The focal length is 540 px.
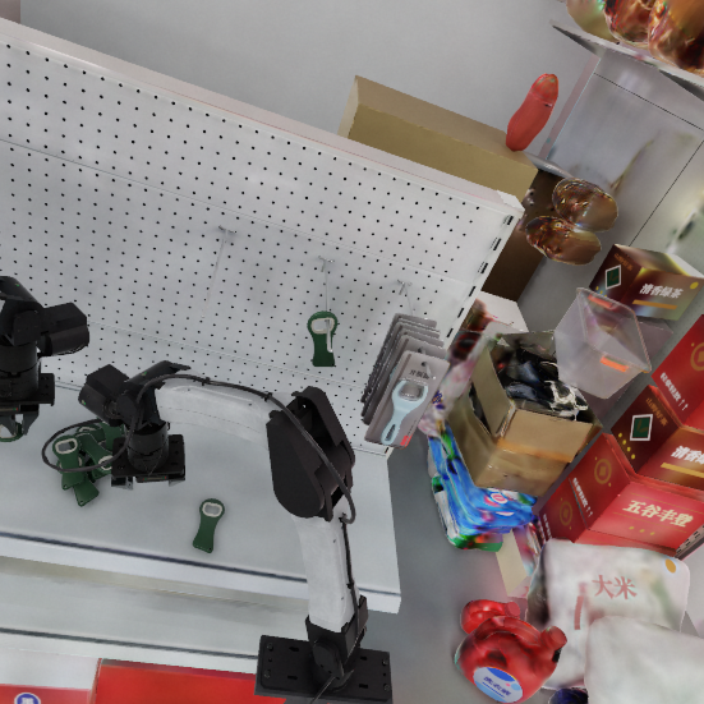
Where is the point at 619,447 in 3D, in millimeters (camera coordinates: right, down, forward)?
(981, 352, 1981)

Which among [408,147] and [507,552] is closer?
[408,147]

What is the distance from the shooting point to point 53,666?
42.44 inches

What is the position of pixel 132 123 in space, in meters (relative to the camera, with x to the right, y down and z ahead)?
(-0.330, -0.344, 0.823)

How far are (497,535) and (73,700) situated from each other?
1.67 metres

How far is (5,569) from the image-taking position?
108.2 cm

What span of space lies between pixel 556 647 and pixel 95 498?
1.41m

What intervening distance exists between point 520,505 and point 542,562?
0.839 feet

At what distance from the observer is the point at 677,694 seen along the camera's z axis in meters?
1.65

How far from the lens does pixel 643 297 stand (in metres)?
2.10

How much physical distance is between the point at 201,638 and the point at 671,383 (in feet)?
5.22

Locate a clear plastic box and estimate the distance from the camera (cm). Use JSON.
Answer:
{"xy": [610, 332], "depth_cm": 212.6}

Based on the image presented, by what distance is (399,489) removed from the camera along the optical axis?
241.6 cm

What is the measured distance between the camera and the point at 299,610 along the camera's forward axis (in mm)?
1209

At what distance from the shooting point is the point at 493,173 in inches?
54.79

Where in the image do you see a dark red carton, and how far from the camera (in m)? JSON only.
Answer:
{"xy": [621, 274], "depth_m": 2.097}

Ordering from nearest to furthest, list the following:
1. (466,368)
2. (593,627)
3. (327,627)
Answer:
(327,627) → (593,627) → (466,368)

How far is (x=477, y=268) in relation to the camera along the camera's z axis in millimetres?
976

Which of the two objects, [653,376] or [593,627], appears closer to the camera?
[593,627]
